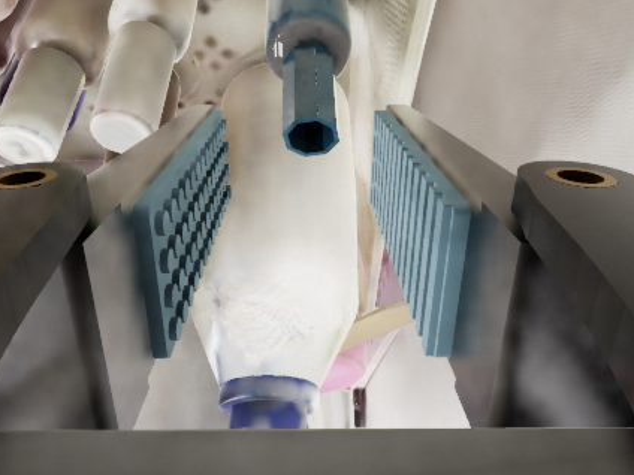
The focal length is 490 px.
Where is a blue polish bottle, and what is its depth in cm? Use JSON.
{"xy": [311, 30], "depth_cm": 14.8}
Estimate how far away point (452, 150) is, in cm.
7.6
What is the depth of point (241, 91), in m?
0.206
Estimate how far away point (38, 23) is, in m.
0.149
